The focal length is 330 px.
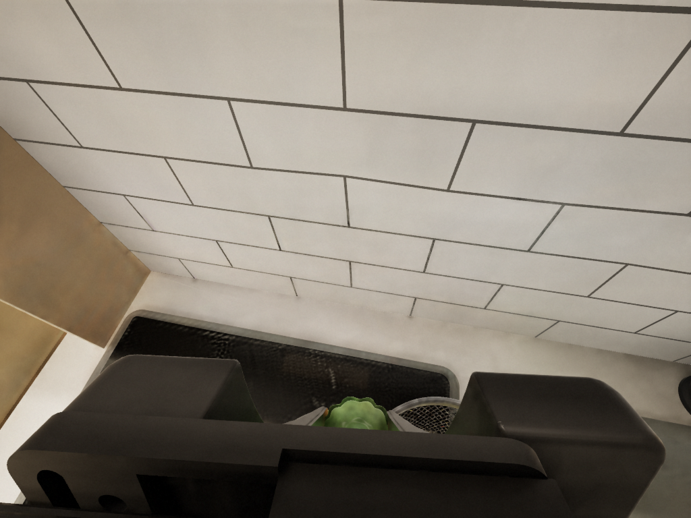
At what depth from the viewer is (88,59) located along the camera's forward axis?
0.441ft

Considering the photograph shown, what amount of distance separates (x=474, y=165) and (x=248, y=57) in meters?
0.098

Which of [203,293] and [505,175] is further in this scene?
[203,293]

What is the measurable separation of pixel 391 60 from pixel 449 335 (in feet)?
0.700

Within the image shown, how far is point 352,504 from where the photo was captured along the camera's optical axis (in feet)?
0.105

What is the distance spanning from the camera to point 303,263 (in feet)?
0.784

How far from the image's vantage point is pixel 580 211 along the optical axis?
0.486 ft

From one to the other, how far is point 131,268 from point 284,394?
174 millimetres

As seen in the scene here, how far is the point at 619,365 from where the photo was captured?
0.818 ft

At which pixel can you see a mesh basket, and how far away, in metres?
[402, 409], 0.185 metres

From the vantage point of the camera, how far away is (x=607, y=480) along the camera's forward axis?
41 mm

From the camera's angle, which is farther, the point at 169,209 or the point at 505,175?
the point at 169,209

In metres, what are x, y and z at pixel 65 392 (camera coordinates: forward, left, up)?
(0.252, 0.215, -0.103)

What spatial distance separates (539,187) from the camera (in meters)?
0.142

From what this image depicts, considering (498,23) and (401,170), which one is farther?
(401,170)

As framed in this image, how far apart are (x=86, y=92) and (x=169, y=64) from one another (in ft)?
0.169

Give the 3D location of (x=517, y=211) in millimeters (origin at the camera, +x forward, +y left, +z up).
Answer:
(156, -81, 23)

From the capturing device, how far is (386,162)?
147 mm
